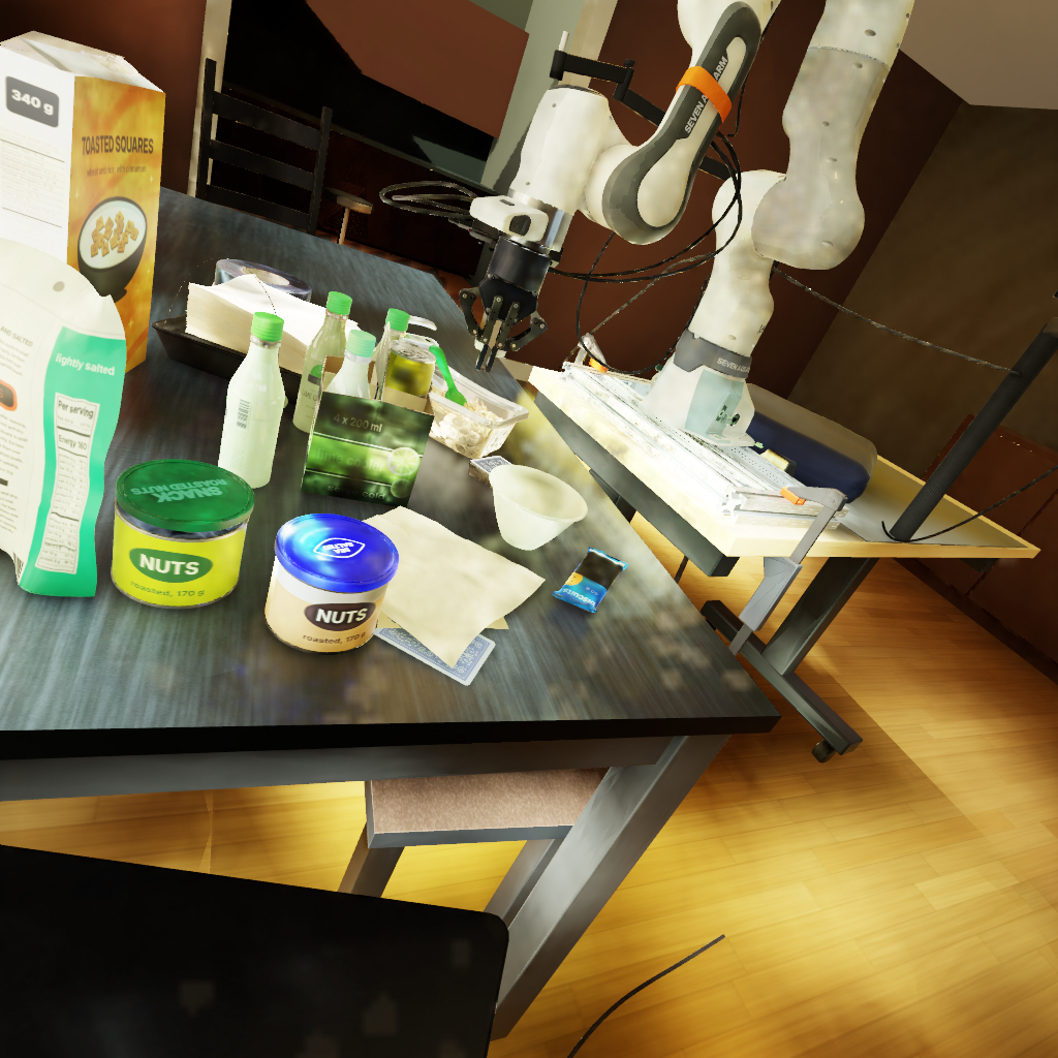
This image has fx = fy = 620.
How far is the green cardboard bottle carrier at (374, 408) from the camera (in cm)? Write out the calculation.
Actual size ≈ 17.4 cm
Opposite edges: (357, 499), (390, 333)
Size in the image = √((390 − 357)² + (499 − 333)²) = 169 px
Distance = focal length × actual size / size in the image = 620 × 17.4 / 169 = 63.8 cm
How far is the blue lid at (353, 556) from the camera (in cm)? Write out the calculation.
Actual size ≈ 8.8 cm
Opposite edges: (274, 540), (397, 565)
Size in the image = √((397 − 274)² + (565 − 540)²) = 126 px
Distance = focal length × actual size / size in the image = 620 × 8.8 / 126 = 43.3 cm
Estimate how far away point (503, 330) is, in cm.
85.5
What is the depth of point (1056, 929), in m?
1.566
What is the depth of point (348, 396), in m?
0.592
